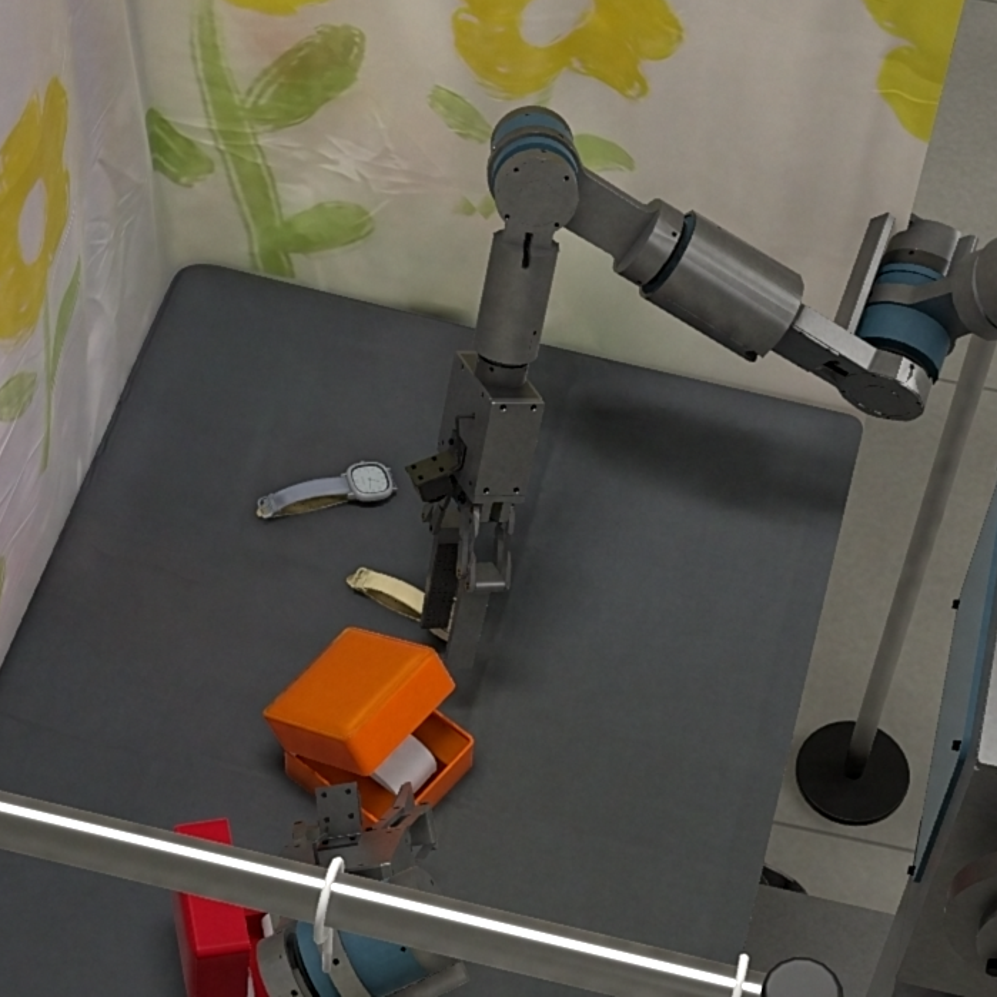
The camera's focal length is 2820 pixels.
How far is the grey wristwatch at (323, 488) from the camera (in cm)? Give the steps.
True span ≈ 10.7 cm
Edges: (258, 500), (392, 477)
Span in pixels = sqrt((392 - 258)^2 + (500 - 477)^2) = 136 px
Distance = focal length * true span / span in pixels = 2820 * 10.7 / 136 = 221.9 cm
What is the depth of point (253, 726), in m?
2.108
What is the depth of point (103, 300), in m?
2.137
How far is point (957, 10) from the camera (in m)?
1.883
